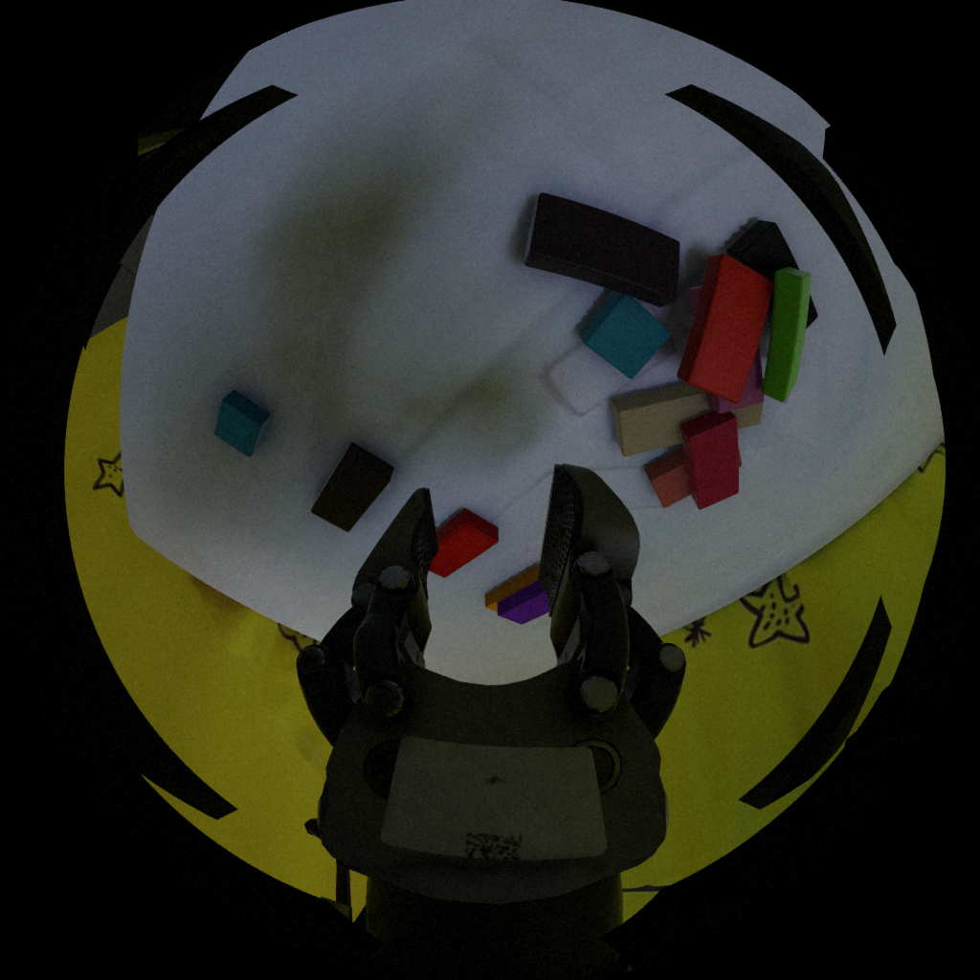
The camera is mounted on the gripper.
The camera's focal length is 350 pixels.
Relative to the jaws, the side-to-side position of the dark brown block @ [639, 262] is 5.6 cm to the right.
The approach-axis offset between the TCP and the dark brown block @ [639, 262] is 3.2 cm.
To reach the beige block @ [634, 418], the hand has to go right.
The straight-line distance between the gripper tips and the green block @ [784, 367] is 14.3 cm.
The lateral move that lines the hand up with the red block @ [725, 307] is 9.5 cm to the right.
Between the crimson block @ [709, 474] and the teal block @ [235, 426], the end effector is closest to the crimson block.
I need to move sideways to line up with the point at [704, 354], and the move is 8.7 cm to the right.
